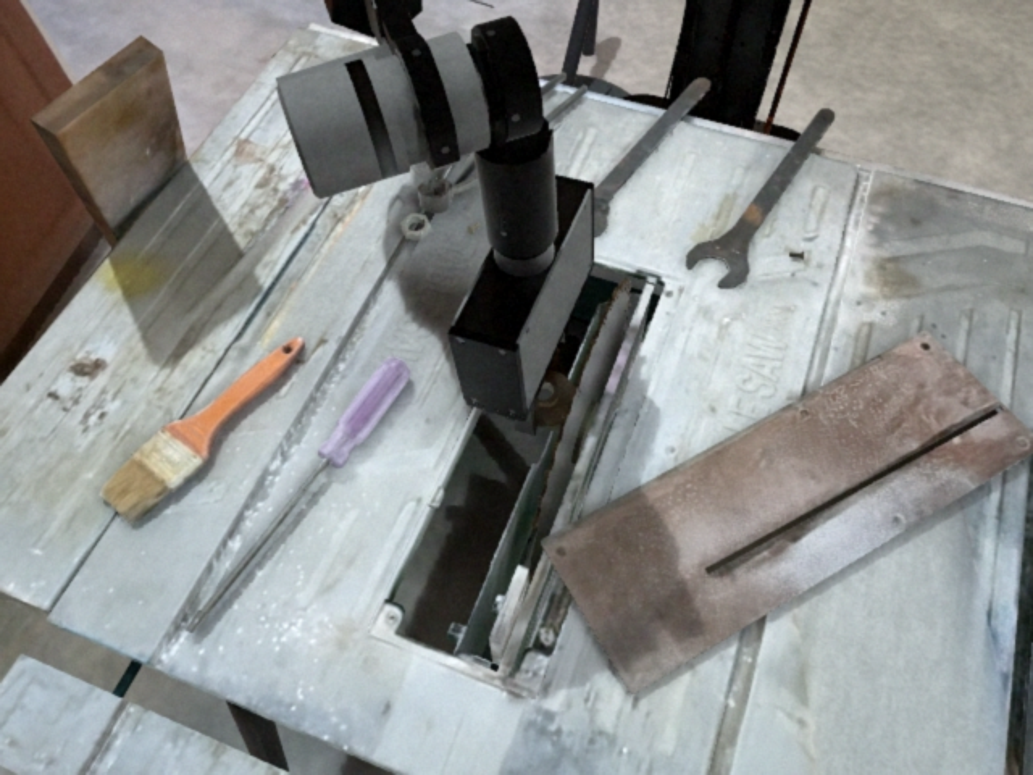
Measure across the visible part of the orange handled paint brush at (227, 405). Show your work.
True size ≈ 18.5 cm
Edge pixels: (113, 508), (303, 338)
Apparent size = √((303 − 113)² + (508 − 338)²) = 255 px
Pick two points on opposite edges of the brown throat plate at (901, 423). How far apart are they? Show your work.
True size ≈ 12.0 cm
Edge pixels: (748, 426), (836, 571)
Apparent size = √((836 − 748)² + (571 − 426)²) = 170 px
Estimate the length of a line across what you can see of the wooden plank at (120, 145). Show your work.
True size ≈ 10.3 cm
Edge pixels: (71, 182), (175, 105)
Apparent size = √((175 − 71)² + (182 − 105)²) = 129 px
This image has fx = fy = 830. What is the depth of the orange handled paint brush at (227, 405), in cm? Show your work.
Depth = focal length × true size / apparent size = 830 × 18.5 / 255 = 60.2 cm
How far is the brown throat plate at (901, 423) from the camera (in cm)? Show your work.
Depth = focal length × true size / apparent size = 830 × 12.0 / 170 = 58.6 cm
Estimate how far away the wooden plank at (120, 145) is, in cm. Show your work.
Depth = focal length × true size / apparent size = 830 × 10.3 / 129 = 66.3 cm
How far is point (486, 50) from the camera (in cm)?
38.3
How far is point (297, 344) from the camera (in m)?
0.66
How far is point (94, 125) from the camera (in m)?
0.59
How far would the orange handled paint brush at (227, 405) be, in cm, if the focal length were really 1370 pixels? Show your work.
Depth = focal length × true size / apparent size = 1370 × 18.5 / 255 = 99.4 cm
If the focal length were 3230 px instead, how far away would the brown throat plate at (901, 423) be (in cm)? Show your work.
Depth = focal length × true size / apparent size = 3230 × 12.0 / 170 = 228.0 cm
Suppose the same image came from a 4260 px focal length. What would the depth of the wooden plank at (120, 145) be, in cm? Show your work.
Depth = focal length × true size / apparent size = 4260 × 10.3 / 129 = 340.1 cm
